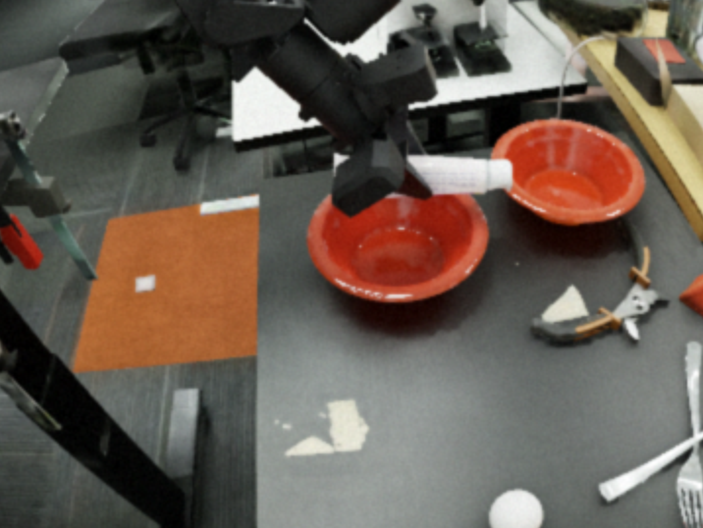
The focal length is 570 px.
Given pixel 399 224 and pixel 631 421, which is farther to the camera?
pixel 399 224

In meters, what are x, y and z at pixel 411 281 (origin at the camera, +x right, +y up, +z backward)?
(0.060, -0.018, -0.567)

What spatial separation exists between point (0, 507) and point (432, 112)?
134.5 centimetres

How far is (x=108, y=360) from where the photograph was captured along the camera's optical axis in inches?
55.91

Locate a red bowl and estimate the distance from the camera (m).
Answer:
(607,187), 0.612 m

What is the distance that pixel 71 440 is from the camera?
2.253 feet

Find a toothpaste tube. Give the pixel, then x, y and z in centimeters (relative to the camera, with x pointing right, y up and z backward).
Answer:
[480, 171], at (12.1, 8.5, -51.7)

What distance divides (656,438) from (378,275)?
1.028ft

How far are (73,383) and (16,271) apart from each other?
4.063ft

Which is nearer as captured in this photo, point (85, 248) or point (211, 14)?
point (211, 14)

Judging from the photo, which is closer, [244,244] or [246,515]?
[246,515]

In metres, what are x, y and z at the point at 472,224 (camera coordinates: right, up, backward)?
(0.118, 0.037, -0.545)

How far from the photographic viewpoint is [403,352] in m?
0.516

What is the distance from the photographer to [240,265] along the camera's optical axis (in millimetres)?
1604

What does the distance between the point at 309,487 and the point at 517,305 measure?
26.0cm

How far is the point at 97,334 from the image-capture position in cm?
148.0

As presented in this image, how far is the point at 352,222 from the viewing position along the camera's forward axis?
0.600m

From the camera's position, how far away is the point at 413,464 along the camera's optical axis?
443mm

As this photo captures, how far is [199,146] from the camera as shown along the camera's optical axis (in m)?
2.022
